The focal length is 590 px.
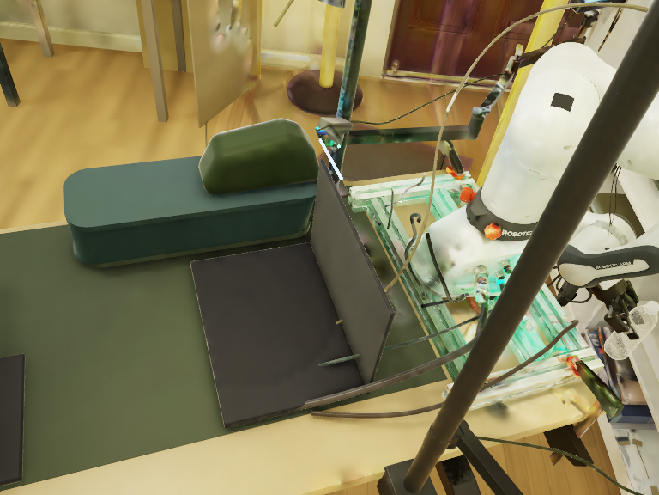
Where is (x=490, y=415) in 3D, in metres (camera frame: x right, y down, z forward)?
(0.254, 0.264, 0.924)

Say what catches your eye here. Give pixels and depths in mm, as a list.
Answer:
- dark green block (263, 150): 970 mm
- clear plastic bottle (617, 342): 1419 mm
- dark grey hinged panels (293, 291): 1026 mm
- teal container (153, 217): 961 mm

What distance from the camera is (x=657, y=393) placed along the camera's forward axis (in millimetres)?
1456

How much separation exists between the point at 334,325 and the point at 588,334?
107.5cm

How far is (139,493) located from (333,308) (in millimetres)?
412

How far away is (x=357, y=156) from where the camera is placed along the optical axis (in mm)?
2548

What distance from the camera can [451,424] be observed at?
0.66 metres

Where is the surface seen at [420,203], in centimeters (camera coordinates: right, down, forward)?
(19.4, -9.4, 124.6)

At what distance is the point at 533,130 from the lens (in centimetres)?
76.0

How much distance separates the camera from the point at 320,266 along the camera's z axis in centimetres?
106.6

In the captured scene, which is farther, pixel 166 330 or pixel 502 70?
pixel 502 70

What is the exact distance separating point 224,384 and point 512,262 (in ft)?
1.71

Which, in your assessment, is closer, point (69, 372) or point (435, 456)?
point (435, 456)

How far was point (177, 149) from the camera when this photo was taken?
8.127ft

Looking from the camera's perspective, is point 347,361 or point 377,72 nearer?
point 347,361

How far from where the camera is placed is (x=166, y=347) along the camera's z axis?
37.16 inches

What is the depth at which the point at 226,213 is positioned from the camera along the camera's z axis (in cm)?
101.1

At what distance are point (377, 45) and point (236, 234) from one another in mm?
2071
